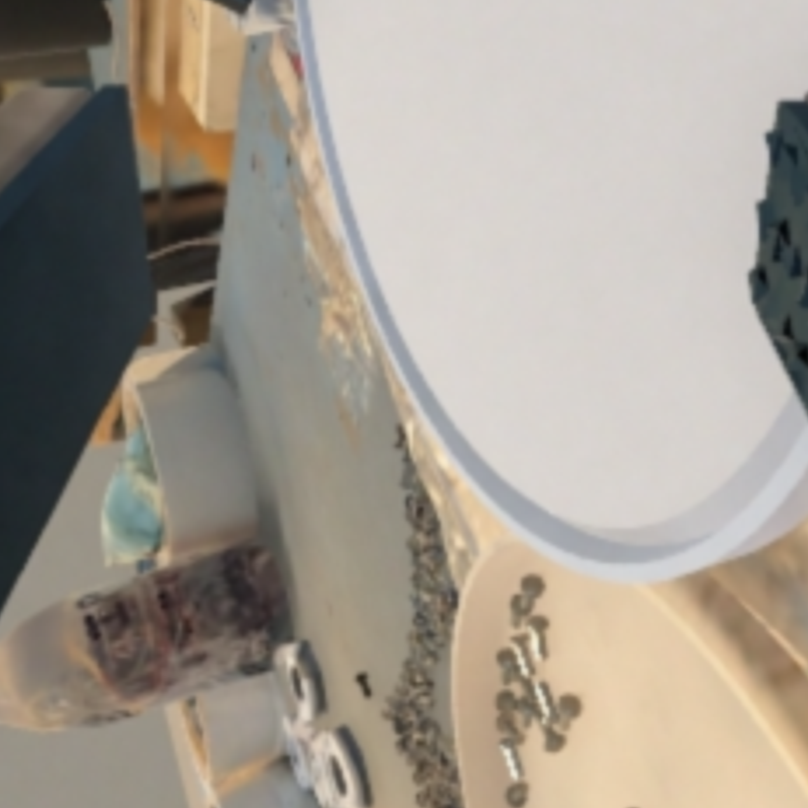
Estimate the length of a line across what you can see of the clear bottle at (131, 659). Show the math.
Physical span ≈ 5.8 cm
Edges: (107, 584), (148, 709)
Span in pixels = √((148 - 107)² + (709 - 584)²) = 132 px
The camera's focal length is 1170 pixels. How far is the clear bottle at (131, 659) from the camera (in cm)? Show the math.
Depth = focal length × physical span / span in pixels = 1170 × 5.8 / 132 = 51.4 cm
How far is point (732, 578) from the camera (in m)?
0.192
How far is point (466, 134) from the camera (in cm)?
18.0
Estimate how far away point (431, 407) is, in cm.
21.9
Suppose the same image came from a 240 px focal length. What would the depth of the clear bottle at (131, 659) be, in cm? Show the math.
Depth = focal length × physical span / span in pixels = 240 × 5.8 / 132 = 10.5 cm
